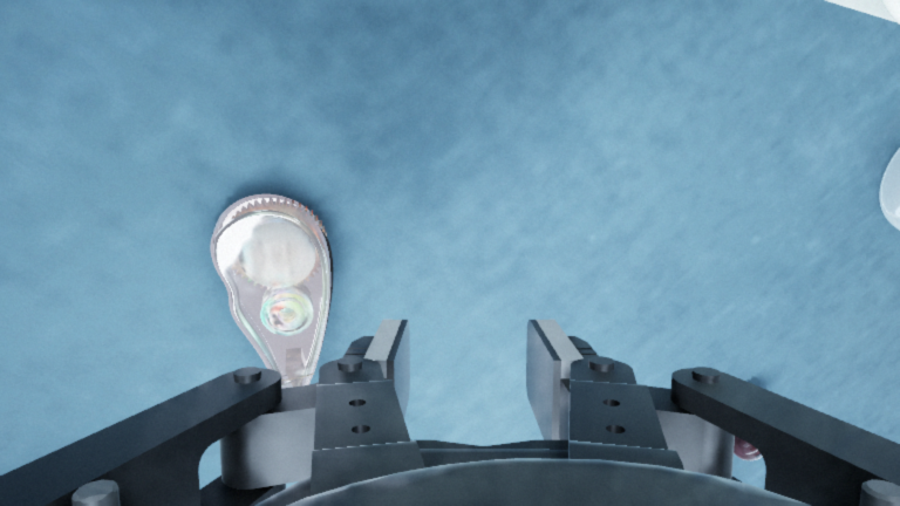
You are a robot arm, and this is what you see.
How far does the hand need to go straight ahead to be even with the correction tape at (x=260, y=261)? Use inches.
2 inches
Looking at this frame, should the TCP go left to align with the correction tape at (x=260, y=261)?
Yes
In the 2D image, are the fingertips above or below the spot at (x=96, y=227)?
Below
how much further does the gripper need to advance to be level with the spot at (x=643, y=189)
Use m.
0.10 meters
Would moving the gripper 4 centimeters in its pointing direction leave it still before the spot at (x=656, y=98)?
Yes
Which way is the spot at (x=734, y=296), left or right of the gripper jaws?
Right
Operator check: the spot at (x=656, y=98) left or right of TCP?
Right
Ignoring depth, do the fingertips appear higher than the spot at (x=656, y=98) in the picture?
No
